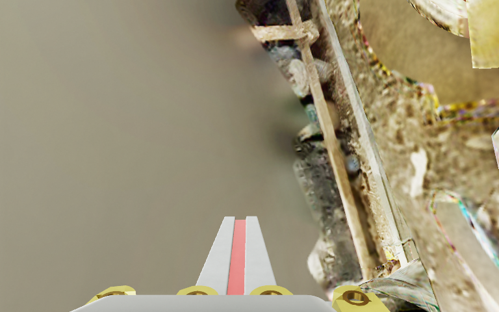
[INFO] the long thin brown strip located at (350, 191) grasp width: 0.3 ft
[INFO] lens-to-long thin brown strip located at (350, 191) distance: 4.6 ft
[INFO] real length of the long thin brown strip located at (350, 191): 2.8 ft
